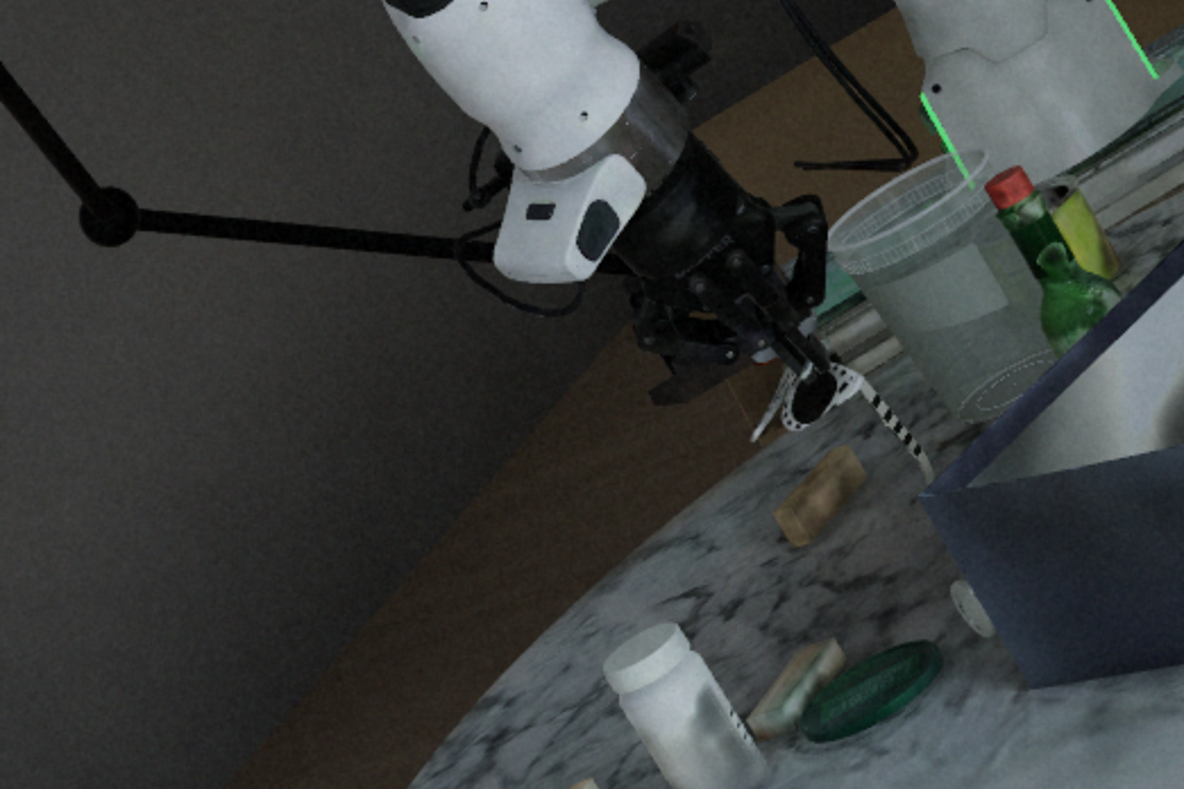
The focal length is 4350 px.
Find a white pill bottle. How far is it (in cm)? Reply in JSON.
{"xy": [720, 758], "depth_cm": 225.6}
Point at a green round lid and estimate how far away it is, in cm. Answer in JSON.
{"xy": [858, 699], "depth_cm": 229.2}
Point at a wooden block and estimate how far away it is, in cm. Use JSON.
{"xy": [842, 465], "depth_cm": 263.4}
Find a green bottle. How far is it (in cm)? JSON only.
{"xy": [1046, 248], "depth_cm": 237.1}
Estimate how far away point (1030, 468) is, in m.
2.205
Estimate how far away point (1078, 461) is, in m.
2.227
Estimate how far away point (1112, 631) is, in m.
2.118
